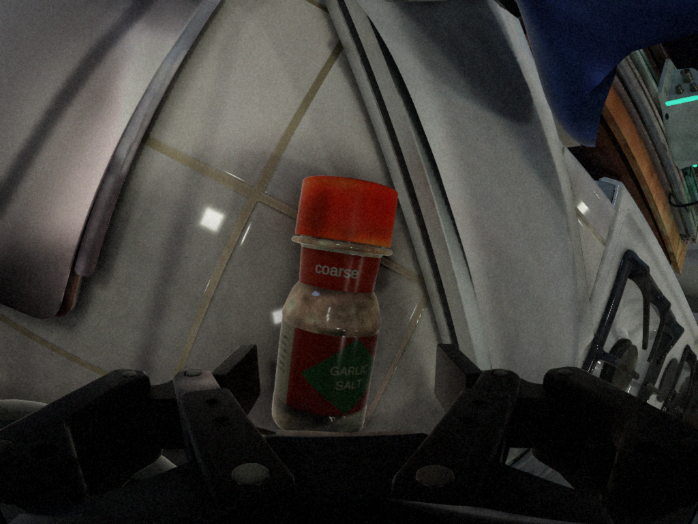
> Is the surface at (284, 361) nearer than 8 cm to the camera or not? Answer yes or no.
No
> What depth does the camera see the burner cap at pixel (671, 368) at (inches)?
Maybe 16.3 in.
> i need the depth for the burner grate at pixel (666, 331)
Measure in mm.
Roughly 384 mm from the viewpoint.
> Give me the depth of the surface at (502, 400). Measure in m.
Approximately 0.066 m.
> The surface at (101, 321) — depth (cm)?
I'd say 14.3 cm.
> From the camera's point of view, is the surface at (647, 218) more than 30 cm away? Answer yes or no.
Yes
